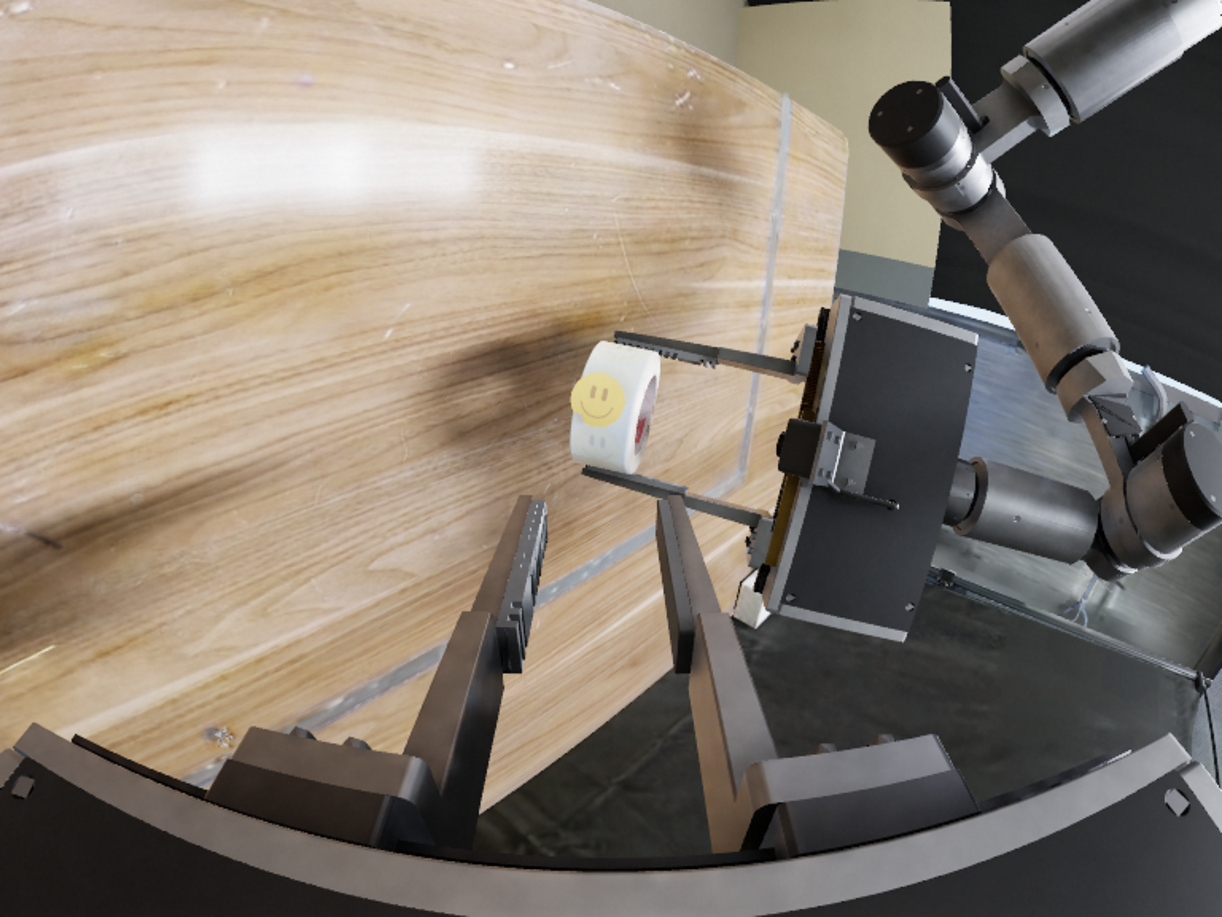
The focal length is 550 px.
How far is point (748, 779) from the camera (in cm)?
5.3
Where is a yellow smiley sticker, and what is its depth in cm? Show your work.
Pixel: (600, 408)
Edges: (571, 399), (625, 399)
Apparent size = 625 − 571 = 54 px
True size ≈ 2.5 cm
Depth = focal length × true size / apparent size = 550 × 2.5 / 54 = 25.5 cm
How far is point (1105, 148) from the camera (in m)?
0.981
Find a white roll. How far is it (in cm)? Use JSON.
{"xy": [637, 366], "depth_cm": 25.8}
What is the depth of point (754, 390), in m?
0.633
